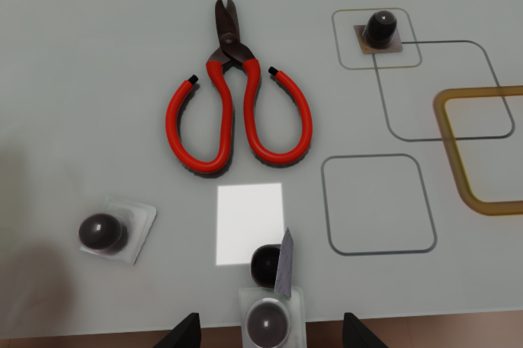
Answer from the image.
Input: Which horizontal and vertical shift centers the end effector on the red handled scissors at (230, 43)?
Output: left: 3.6 cm; up: 13.1 cm
Input: Is point (66, 317) to the gripper's left or to its right?
Output: left
Input: what's the forward distance to the red handled scissors from the fingertips along the tool axis
Output: about 15.8 cm
